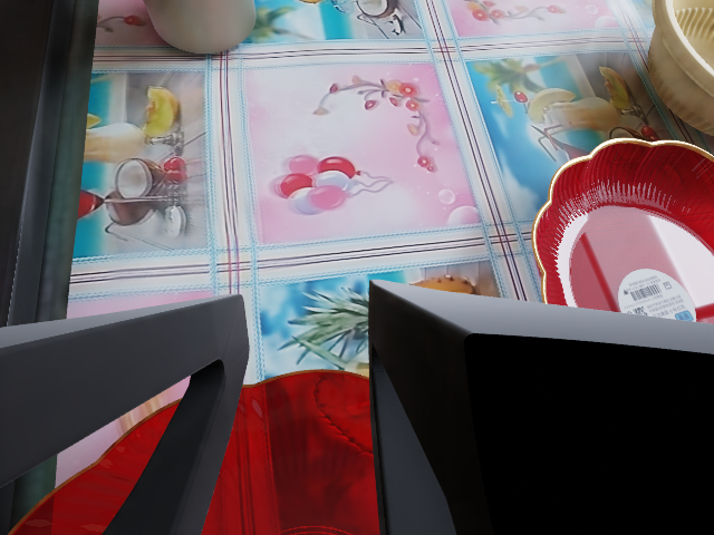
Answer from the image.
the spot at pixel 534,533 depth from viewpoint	1.9 cm
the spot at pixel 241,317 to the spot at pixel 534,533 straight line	6.5 cm
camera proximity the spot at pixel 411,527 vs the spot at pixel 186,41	the spot at pixel 411,527
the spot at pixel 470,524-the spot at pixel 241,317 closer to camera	the spot at pixel 470,524
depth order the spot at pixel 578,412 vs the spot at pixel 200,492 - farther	the spot at pixel 200,492
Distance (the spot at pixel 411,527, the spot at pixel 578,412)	3.0 cm
